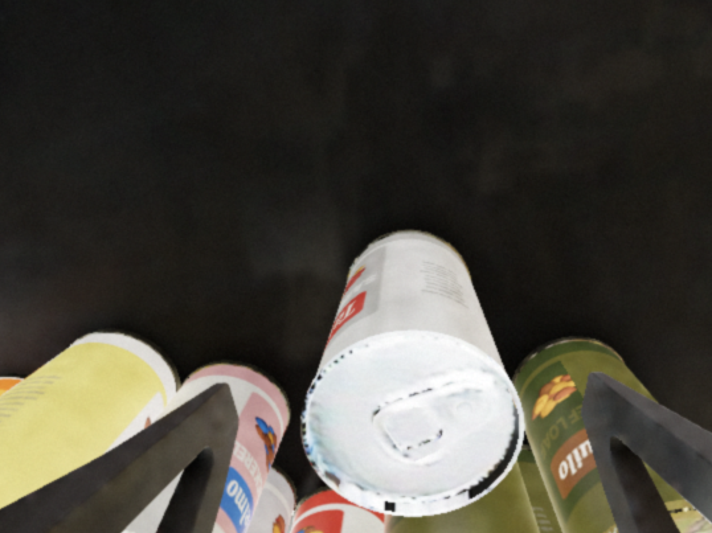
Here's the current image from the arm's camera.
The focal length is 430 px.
[request] How far off is the white can near (x=457, y=429) from whoever took this picture?
[A] 0.307m
[B] 0.176m
[C] 0.101m
[D] 0.058m
[reply] C
[request] If I drew a straight line from the white can near (x=457, y=429) to pixel (x=594, y=413), how long would it be?
[A] 0.033m
[B] 0.018m
[reply] A
[request] What is the distance between the camera and pixel (x=216, y=443)?
[A] 0.387m
[B] 0.199m
[C] 0.102m
[D] 0.052m
[reply] C
[request] Estimate how far from the lens pixel (x=406, y=363) is.
[A] 0.145m
[B] 0.098m
[C] 0.045m
[D] 0.066m
[reply] B
[request] Let me know the depth of pixel (x=438, y=318).
[A] 0.103m
[B] 0.180m
[reply] A
[request] Distance, pixel (x=216, y=443) to pixel (x=626, y=398)?
[A] 0.090m
[B] 0.138m
[C] 0.058m
[D] 0.038m
[reply] A
[request] Which has the larger distance to the camera, pixel (x=626, y=398) or pixel (x=584, y=357)?
[A] pixel (x=626, y=398)
[B] pixel (x=584, y=357)
[reply] B
